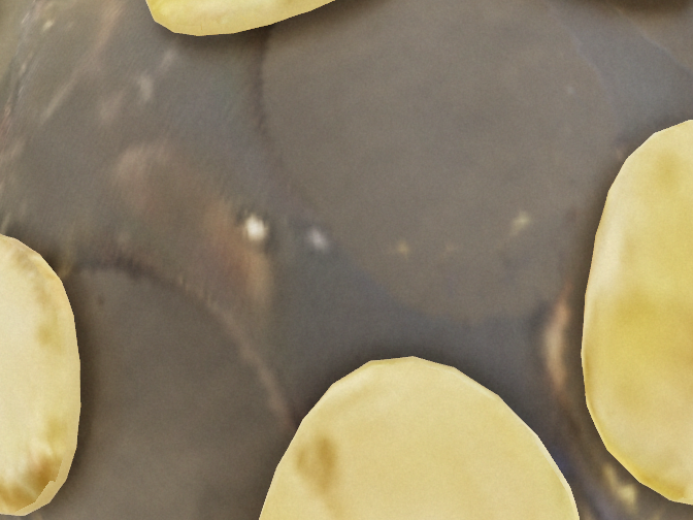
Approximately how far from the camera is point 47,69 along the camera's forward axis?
5.16 inches

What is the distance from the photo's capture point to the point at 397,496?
0.253 ft

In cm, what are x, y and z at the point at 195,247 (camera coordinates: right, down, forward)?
(-3.5, -0.3, 10.6)

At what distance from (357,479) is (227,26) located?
111mm

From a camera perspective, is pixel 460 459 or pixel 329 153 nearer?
pixel 460 459

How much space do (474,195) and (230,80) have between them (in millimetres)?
69

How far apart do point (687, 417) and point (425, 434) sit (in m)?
0.053

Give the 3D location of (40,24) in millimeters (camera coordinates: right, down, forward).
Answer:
(-119, -90, 139)

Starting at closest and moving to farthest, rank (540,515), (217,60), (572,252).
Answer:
1. (540,515)
2. (572,252)
3. (217,60)

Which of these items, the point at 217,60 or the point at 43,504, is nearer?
the point at 43,504

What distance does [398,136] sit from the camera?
0.104 metres

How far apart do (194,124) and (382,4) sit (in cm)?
5.8

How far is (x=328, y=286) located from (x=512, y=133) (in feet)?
0.176

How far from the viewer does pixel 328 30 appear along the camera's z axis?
0.115 m

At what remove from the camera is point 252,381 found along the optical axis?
0.097 m

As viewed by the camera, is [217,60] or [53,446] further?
[217,60]

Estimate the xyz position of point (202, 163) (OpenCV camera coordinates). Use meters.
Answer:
(-0.035, -0.024, 0.111)

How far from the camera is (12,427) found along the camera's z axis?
0.094 m

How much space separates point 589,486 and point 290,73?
119mm

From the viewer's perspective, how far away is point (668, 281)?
77 mm

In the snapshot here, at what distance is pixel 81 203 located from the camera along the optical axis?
0.376 feet

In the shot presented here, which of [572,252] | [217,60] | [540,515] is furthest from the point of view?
[217,60]

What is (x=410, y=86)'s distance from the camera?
4.21 inches
